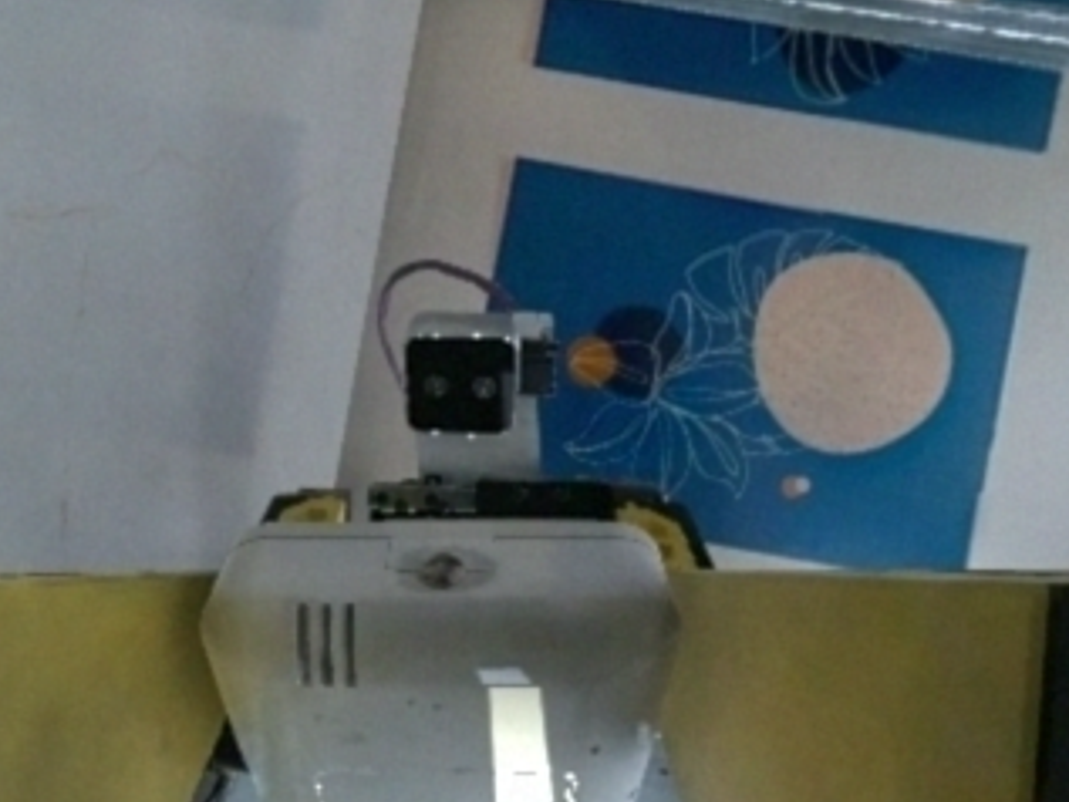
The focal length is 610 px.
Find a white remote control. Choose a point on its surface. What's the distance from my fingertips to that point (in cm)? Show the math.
Where the fingertips would meet: pixel (445, 618), depth ≈ 8.7 cm
White remote control: pixel (382, 682), depth ≈ 6.5 cm
Ahead = object depth - fingertip depth = 6.5 - 8.7 = -2.2 cm
Right of the fingertips ≈ -0.6 cm
Down from the fingertips ≈ -0.1 cm
Total distance = √(ahead² + right² + down²) = √((-2.2)² + (-0.6)² + (-0.1)²) = 2.3 cm
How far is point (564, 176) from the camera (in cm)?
73.5
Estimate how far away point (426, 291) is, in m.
0.74
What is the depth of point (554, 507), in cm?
23.5
